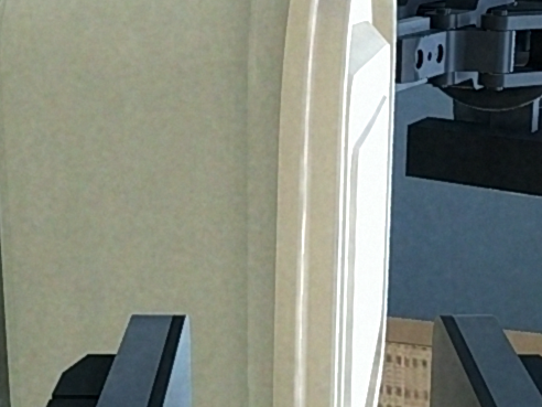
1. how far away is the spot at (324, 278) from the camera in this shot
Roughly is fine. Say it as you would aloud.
fourteen centimetres
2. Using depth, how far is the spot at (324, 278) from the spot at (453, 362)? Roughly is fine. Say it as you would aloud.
three centimetres
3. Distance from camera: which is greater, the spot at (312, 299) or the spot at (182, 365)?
the spot at (312, 299)
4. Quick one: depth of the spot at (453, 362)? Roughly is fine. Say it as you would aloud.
eleven centimetres
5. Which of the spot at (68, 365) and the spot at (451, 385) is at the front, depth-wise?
the spot at (451, 385)
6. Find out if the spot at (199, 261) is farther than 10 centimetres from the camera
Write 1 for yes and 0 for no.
1
